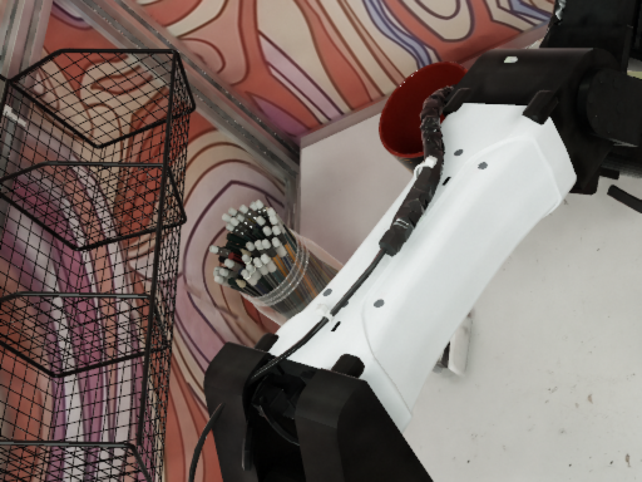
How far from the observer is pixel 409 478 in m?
0.50

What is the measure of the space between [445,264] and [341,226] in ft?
2.17

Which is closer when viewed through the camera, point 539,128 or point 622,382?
point 539,128

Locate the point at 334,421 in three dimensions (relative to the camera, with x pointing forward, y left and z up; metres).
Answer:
(0.463, -0.005, -0.074)

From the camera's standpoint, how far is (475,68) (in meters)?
0.61

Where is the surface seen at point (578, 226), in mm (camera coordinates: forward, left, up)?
(1003, -230, 13)

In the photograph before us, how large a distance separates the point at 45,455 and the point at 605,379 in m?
0.45

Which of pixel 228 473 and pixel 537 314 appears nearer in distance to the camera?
pixel 228 473

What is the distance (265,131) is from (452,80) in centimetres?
30.2

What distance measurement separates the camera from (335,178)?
1233 mm

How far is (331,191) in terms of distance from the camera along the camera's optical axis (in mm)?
1227

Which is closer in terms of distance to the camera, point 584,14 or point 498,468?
point 584,14

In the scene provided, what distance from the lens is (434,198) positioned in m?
0.54

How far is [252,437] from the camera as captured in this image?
0.51 metres

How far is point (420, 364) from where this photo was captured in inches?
20.54

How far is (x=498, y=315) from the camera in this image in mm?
1010

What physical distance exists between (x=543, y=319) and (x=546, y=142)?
442 millimetres
